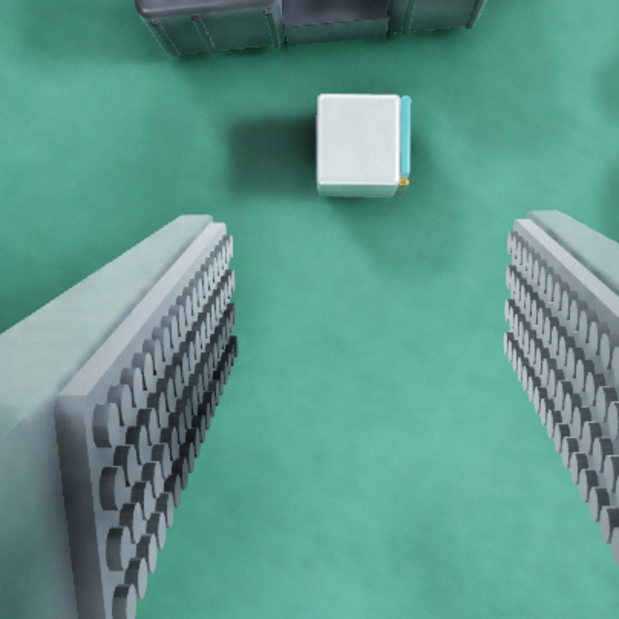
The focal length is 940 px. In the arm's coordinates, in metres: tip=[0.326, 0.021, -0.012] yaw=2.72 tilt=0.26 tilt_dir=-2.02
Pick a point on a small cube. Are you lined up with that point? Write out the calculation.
Small cube: pixel (377, 143)
Where the gripper would land: (364, 297)
Offset right in the picture ≈ 0.002 m
Offset up in the picture ≈ 0.026 m
Picture right, in the arm's axes = (cos(yaw), sin(yaw)) = (cos(2.72), sin(2.72)) = (-0.912, 0.409)
Picture up, in the arm's axes = (-sin(yaw), cos(yaw)) = (-0.409, -0.912)
Move = offset right × picture right + offset up × picture up = 0.002 × (-0.912, 0.409) + 0.026 × (-0.409, -0.912) = (-0.012, -0.023) m
Target = tip + move = (0.326, 0.021) + (-0.012, -0.023) = (0.314, -0.002) m
Length of the move = √((-0.012)² + (-0.023)²) = 0.026 m
Lined up (within 0.02 m)? 0.026 ≥ 0.02, so no
